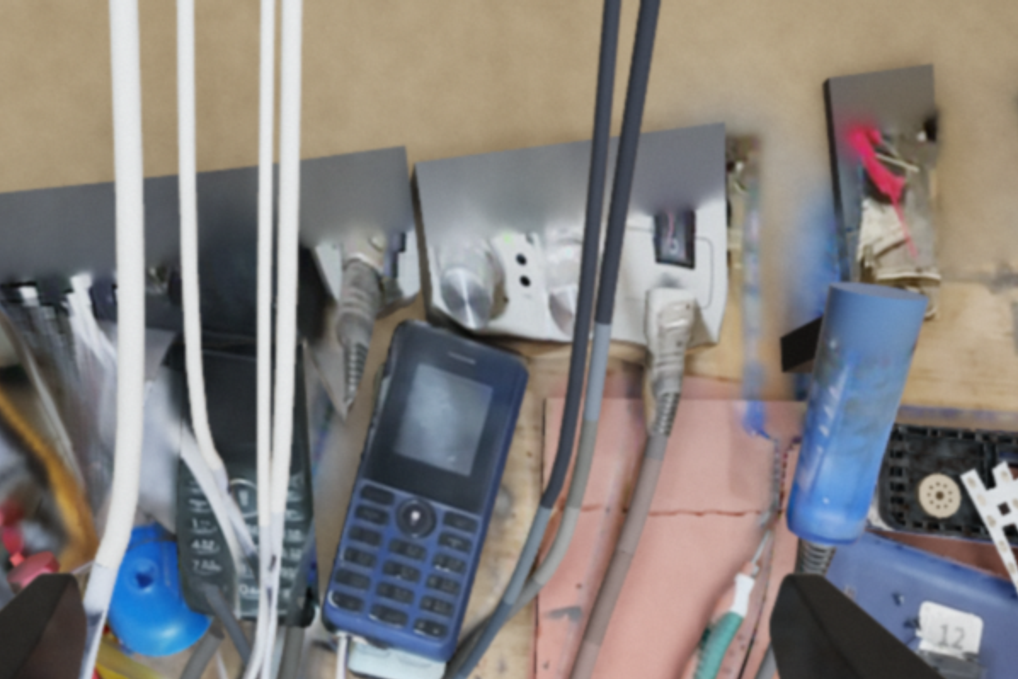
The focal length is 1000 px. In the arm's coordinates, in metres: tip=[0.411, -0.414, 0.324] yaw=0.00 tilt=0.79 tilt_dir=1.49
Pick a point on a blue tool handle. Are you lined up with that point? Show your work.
Blue tool handle: at (843, 439)
Where the gripper would land if lowered vertically: (352, 591)
Error right in the image ≈ 0.164 m
Error up in the image ≈ 0.051 m
Image right, in the arm's axes = (cos(yaw), sin(yaw)) = (cos(0.00), sin(0.00)) = (1.000, 0.000)
Image up, in the arm's axes = (-sin(yaw), cos(yaw)) = (0.000, 1.000)
Move = error right * image right + error up * image up = 0.164 * (1.000, 0.000) + 0.051 * (0.000, 1.000) = (0.164, 0.051) m
Target = tip + move = (0.411, -0.414) + (0.164, 0.051) = (0.575, -0.363) m
Length of the move = sqrt(0.164^2 + 0.051^2) = 0.172 m
Lined up (within 0.02 m)? 0.172 >= 0.02, so no
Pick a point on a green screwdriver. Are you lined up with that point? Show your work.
Green screwdriver: at (700, 676)
Where the gripper would land if lowered vertically: (352, 591)
Error right in the image ≈ 0.132 m
Error up in the image ≈ -0.032 m
Image right, in the arm's axes = (cos(yaw), sin(yaw)) = (cos(0.00), sin(0.00)) = (1.000, 0.000)
Image up, in the arm's axes = (-sin(yaw), cos(yaw)) = (0.000, 1.000)
Move = error right * image right + error up * image up = 0.132 * (1.000, 0.000) + (-0.032) * (0.000, 1.000) = (0.132, -0.032) m
Target = tip + move = (0.411, -0.414) + (0.132, -0.032) = (0.543, -0.446) m
Length of the move = sqrt(0.132^2 + (-0.032)^2) = 0.136 m
Lined up (within 0.02 m)? 0.136 >= 0.02, so no
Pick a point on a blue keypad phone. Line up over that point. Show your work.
Blue keypad phone: at (446, 470)
Where the gripper would land if lowered vertically: (352, 591)
Error right in the image ≈ 0.034 m
Error up in the image ≈ 0.044 m
Image right, in the arm's axes = (cos(yaw), sin(yaw)) = (cos(0.00), sin(0.00)) = (1.000, 0.000)
Image up, in the arm's axes = (-sin(yaw), cos(yaw)) = (0.000, 1.000)
Move = error right * image right + error up * image up = 0.034 * (1.000, 0.000) + 0.044 * (0.000, 1.000) = (0.034, 0.044) m
Target = tip + move = (0.411, -0.414) + (0.034, 0.044) = (0.445, -0.370) m
Length of the move = sqrt(0.034^2 + 0.044^2) = 0.056 m
Lined up before the move (within 0.02 m)? 0.056 >= 0.02, so no
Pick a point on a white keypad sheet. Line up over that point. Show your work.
White keypad sheet: at (989, 506)
Where the gripper would land if lowered vertically: (352, 591)
Error right in the image ≈ 0.250 m
Error up in the image ≈ 0.033 m
Image right, in the arm's axes = (cos(yaw), sin(yaw)) = (cos(0.00), sin(0.00)) = (1.000, 0.000)
Image up, in the arm's axes = (-sin(yaw), cos(yaw)) = (0.000, 1.000)
Move = error right * image right + error up * image up = 0.250 * (1.000, 0.000) + 0.033 * (0.000, 1.000) = (0.250, 0.033) m
Target = tip + move = (0.411, -0.414) + (0.250, 0.033) = (0.661, -0.381) m
Length of the move = sqrt(0.250^2 + 0.033^2) = 0.252 m
Lined up before the move (within 0.02 m)? 0.252 >= 0.02, so no
